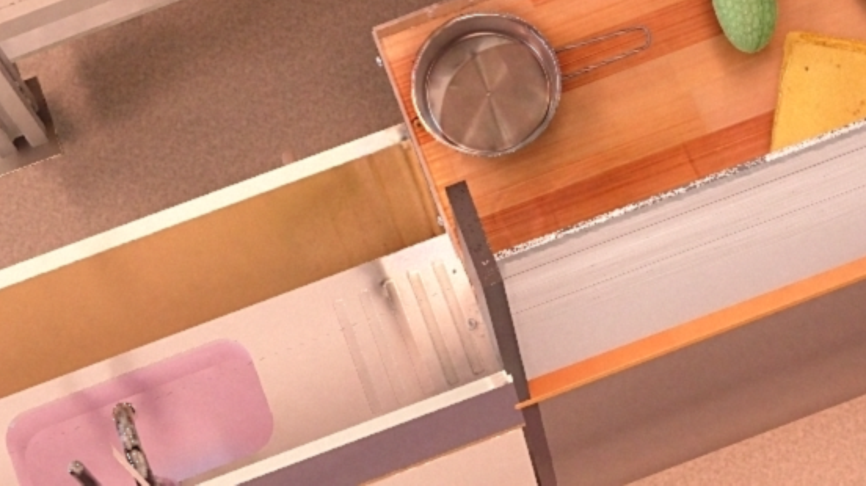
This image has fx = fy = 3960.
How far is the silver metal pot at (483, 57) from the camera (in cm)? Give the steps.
Actual span: about 8.0 cm
Edges: (521, 147), (533, 26)
Apparent span = sqrt((533 - 521)^2 + (147 - 26)^2) = 122 px
Distance = focal length * actual span / apparent span = 3960 * 8.0 / 122 = 259.7 cm
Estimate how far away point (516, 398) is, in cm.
251.6
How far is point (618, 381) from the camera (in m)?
2.59
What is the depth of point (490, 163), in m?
2.58
